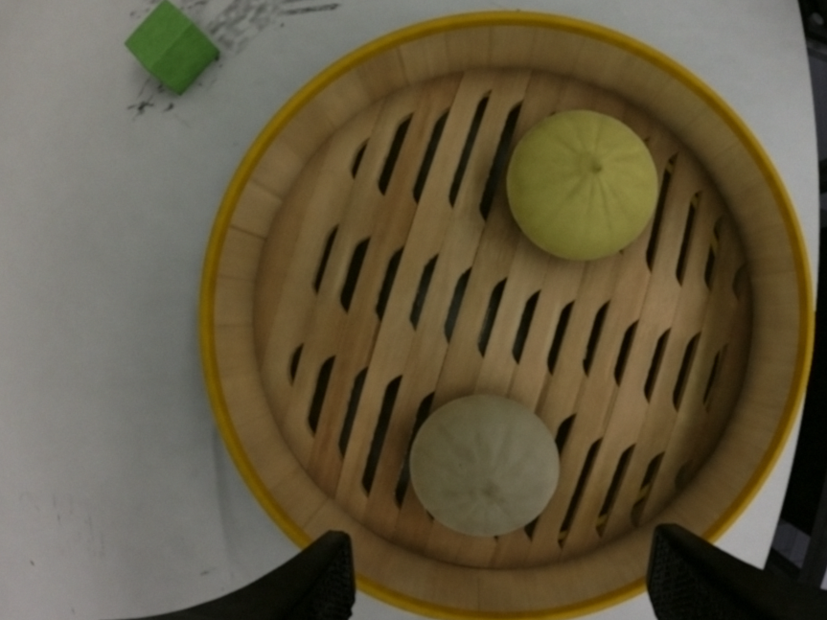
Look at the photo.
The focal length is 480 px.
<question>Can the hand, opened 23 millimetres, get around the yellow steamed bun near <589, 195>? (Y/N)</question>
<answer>N.</answer>
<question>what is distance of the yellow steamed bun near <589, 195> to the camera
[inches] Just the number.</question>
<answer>5.8</answer>
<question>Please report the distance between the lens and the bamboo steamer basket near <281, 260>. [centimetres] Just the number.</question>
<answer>18.1</answer>
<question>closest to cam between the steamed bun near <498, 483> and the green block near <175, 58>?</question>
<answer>steamed bun</answer>
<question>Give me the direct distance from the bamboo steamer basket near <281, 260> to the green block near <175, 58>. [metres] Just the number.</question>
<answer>0.129</answer>
